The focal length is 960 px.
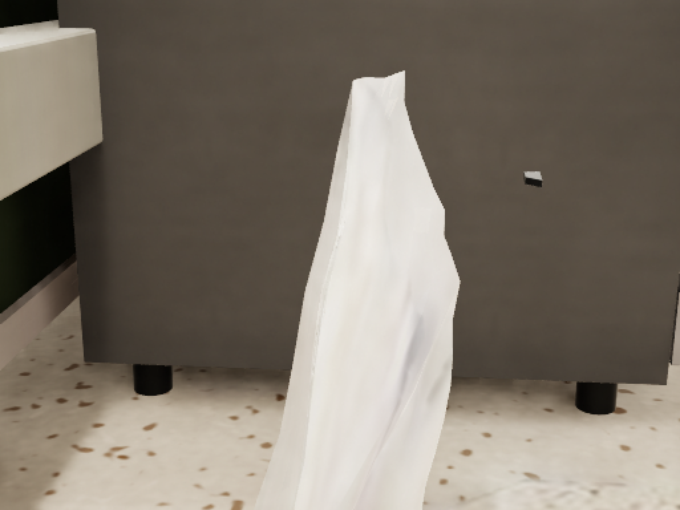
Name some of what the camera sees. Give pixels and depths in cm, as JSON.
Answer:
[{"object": "crumpled white sheet", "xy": [381, 299], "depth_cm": 70.8}]

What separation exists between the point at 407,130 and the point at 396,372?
18.6 centimetres

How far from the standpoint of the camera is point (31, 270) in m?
1.071

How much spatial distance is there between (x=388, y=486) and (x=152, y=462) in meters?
0.291

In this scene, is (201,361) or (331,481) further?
(201,361)

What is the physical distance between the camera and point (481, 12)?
89.6 centimetres

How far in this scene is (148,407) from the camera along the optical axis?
3.426ft

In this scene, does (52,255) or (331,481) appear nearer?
(331,481)

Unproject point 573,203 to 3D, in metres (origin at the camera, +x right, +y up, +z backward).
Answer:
(0.228, 0.050, -0.940)

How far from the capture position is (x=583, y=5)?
887mm

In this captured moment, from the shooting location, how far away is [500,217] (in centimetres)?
95.0

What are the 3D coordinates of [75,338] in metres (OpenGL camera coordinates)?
(-0.340, -0.107, -1.236)

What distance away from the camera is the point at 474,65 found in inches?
35.85

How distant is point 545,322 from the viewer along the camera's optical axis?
0.977m

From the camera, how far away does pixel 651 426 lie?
1007mm

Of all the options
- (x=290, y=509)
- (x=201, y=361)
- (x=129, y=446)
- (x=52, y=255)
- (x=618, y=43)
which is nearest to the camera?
(x=290, y=509)

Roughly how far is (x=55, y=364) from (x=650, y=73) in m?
0.744

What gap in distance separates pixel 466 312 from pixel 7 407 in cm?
50.4
